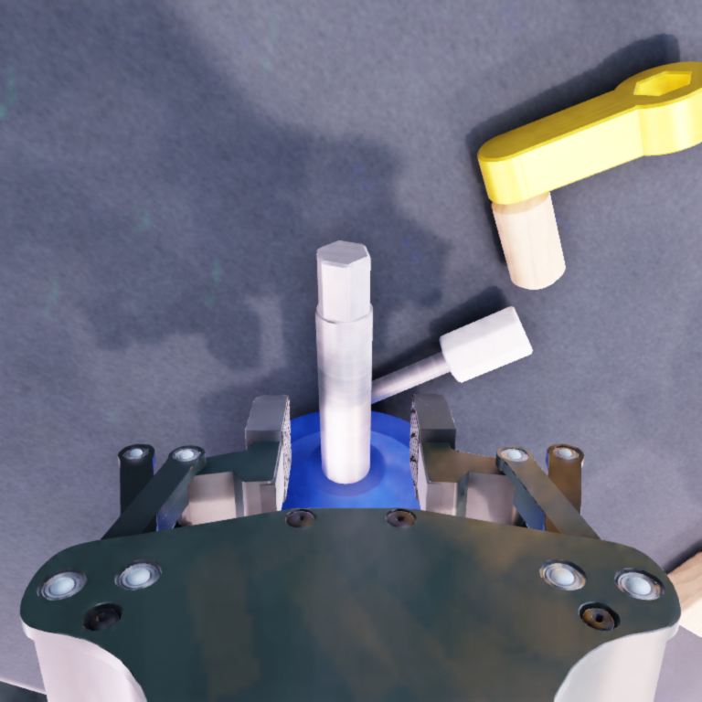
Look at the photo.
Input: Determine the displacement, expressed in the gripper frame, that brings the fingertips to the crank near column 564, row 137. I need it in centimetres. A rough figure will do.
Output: 5 centimetres to the right, 7 centimetres up, 1 centimetre forward
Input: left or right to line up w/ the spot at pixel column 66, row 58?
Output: left
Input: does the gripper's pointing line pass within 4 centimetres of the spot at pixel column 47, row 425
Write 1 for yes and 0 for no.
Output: 0
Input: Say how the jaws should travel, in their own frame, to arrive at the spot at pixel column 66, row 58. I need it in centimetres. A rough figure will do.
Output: 6 centimetres to the left, 8 centimetres up, 1 centimetre forward
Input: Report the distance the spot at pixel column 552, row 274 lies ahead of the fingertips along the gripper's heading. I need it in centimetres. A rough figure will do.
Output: 2 centimetres
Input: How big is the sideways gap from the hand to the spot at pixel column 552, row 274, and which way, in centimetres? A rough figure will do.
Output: 5 centimetres to the right
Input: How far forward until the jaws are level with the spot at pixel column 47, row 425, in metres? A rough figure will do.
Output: 0.02 metres
